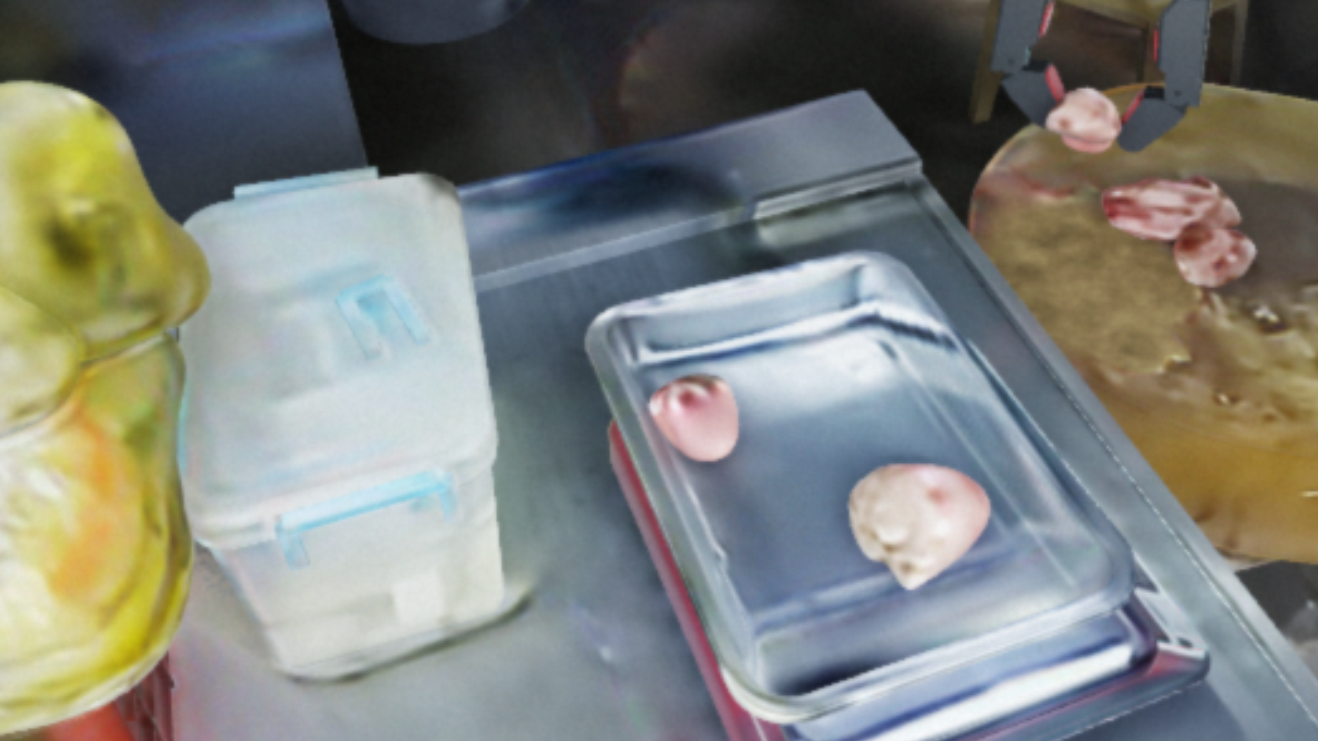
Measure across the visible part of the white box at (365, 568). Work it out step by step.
Physical size ≈ 17.2 cm
Edges: (242, 604), (498, 531)
Size in the image = sqrt((498 - 242)^2 + (604 - 531)^2) = 266 px
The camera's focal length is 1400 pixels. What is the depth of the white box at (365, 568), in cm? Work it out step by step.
Distance from the camera = focal length * physical size / size in the image = 1400 * 17.2 / 266 = 90.5 cm
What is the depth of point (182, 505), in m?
0.849
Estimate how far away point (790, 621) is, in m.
0.873
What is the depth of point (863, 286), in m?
1.085
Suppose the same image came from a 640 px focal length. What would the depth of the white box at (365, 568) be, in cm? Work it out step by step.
Distance from the camera = focal length * physical size / size in the image = 640 * 17.2 / 266 = 41.4 cm
